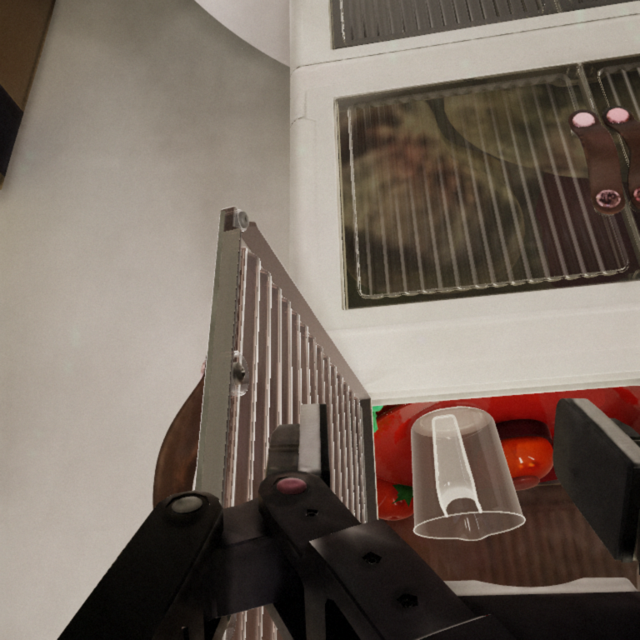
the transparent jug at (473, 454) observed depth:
17.9 inches.
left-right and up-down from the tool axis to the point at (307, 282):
Left 1.2 inches, down 0.6 inches.
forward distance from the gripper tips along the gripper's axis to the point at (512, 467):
11.8 inches.
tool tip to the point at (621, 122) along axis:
12.4 inches.
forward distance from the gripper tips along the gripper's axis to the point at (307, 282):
10.7 inches.
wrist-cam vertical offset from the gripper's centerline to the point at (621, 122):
Up 3.6 inches.
